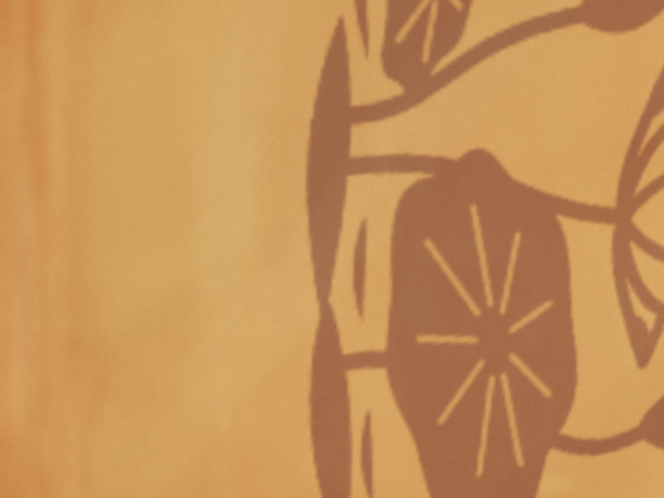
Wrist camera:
The scene depth at the spot at (222,313) is 13 cm.
The distance between the lens and the spot at (229,419) is 14 cm.
From where the picture was taken, the spot at (197,276) is about 13 cm away.
The z-distance from the camera to the spot at (75,347) is 13 cm.
The vector from the spot at (570,20) to the spot at (197,276) has a length of 4 cm.
From where the picture was taken, the spot at (570,20) is about 14 cm away.
